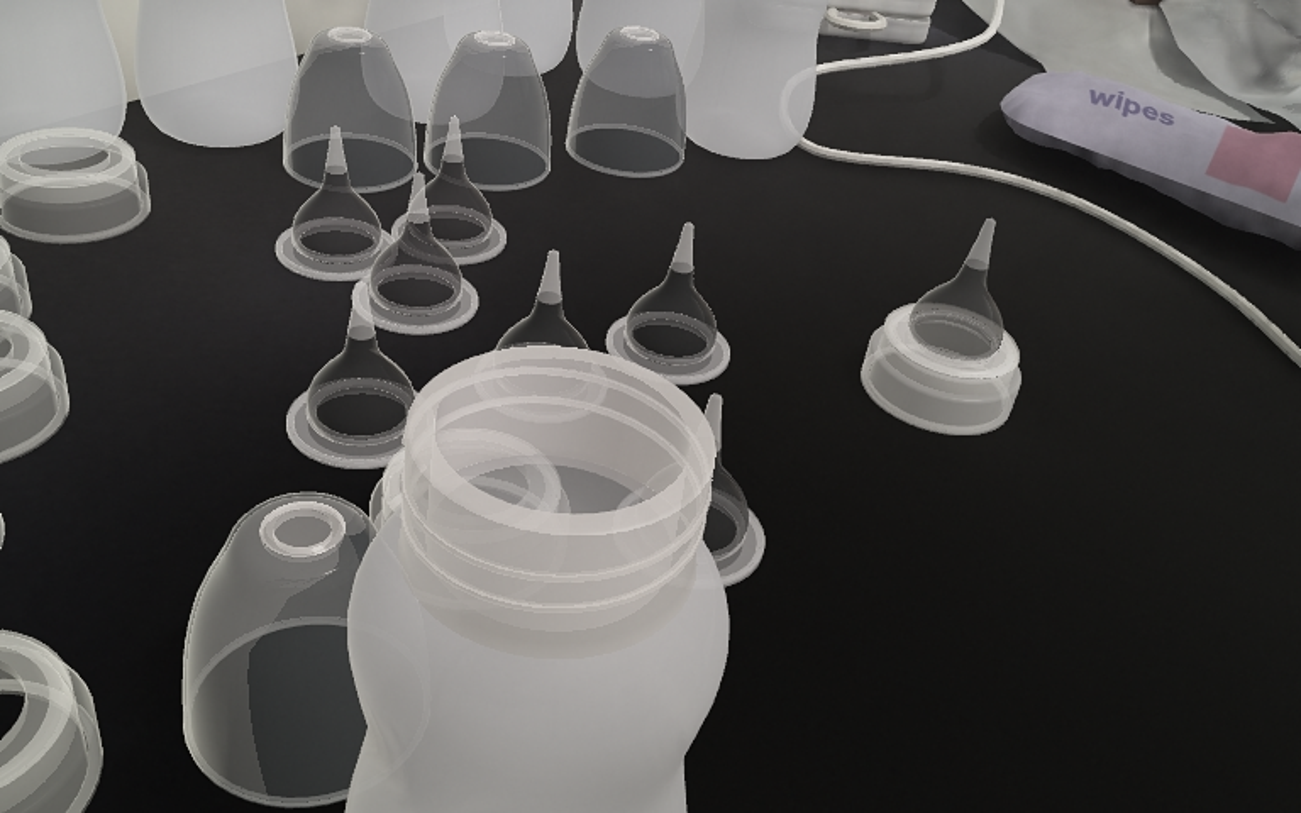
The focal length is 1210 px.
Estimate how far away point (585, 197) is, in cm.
42.3
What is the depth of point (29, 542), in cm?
25.5
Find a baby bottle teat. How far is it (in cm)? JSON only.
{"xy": [349, 224], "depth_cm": 35.5}
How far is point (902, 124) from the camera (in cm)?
52.2
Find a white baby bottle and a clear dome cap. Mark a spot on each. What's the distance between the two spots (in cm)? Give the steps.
White baby bottle: pixel (539, 664), depth ≈ 13.9 cm
Clear dome cap: pixel (627, 109), depth ≈ 42.9 cm
Difference across the image ≈ 13.5 cm
Depth difference = 42.9 − 13.9 = 29.0 cm
Straight-line distance = √(difference across the image² + depth difference²) = √(13.5² + 29.0²) = 32.0 cm
